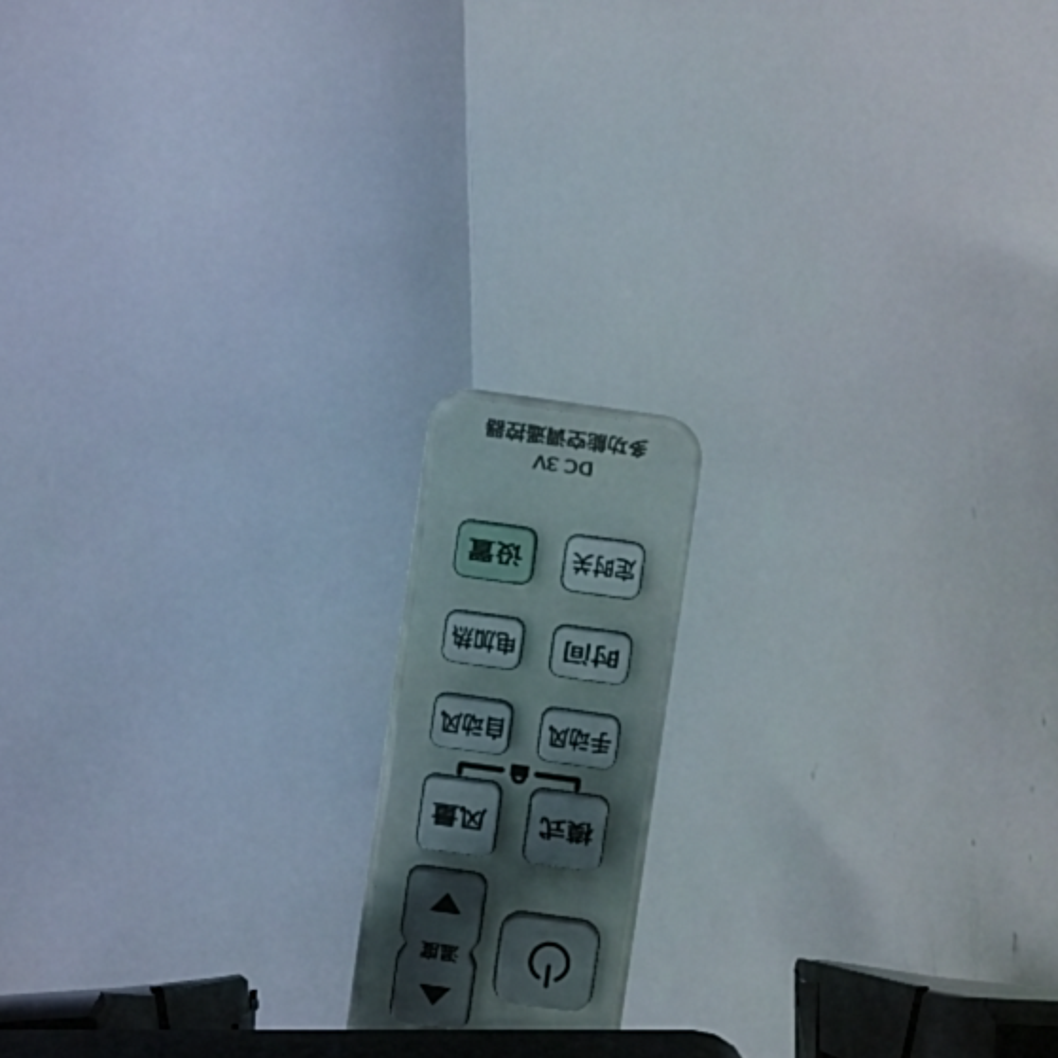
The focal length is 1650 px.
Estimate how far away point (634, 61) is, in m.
0.469
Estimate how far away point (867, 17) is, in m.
0.348
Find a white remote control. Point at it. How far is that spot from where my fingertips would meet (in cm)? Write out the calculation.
Where the fingertips would meet: pixel (530, 1029), depth ≈ 20.4 cm
White remote control: pixel (485, 809), depth ≈ 21.0 cm
Forward = object depth - fingertip depth = 21.0 - 20.4 = 0.6 cm
Right of the fingertips ≈ -0.6 cm
Down from the fingertips ≈ -2.6 cm
Straight-line distance = sqrt(forward^2 + right^2 + down^2) = sqrt(0.6^2 + (-0.6)^2 + (-2.6)^2) = 2.7 cm
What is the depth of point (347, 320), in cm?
68.1
